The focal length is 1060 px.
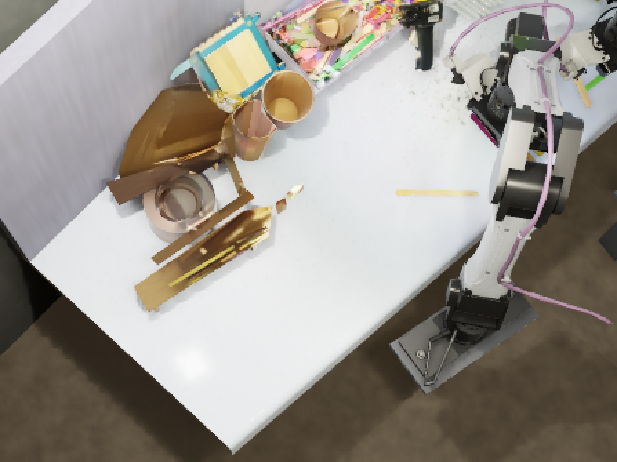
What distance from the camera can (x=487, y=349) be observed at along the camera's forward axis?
1687mm

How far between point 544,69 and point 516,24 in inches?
7.60

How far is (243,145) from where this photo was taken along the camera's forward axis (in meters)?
1.72

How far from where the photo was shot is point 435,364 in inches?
65.51

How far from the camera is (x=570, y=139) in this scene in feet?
4.40

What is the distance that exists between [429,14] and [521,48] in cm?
31.4

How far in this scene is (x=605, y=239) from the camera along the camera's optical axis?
2.09 m

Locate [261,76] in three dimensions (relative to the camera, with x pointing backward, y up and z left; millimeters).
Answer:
(-1711, 249, 76)

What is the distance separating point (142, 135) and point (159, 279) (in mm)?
230

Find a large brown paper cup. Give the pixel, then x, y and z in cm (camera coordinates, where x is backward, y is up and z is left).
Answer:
[290,91], at (-176.8, 23.1, 3.1)

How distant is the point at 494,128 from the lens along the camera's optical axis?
1.68 m

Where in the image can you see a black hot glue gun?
[420, 39]

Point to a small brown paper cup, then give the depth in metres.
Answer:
(344, 18), 1.781 metres

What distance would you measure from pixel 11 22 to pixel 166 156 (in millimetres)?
481

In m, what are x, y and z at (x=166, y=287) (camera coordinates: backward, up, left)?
(-1.654, -0.089, 0.224)

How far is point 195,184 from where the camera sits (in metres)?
1.71

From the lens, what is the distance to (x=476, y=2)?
1.89m
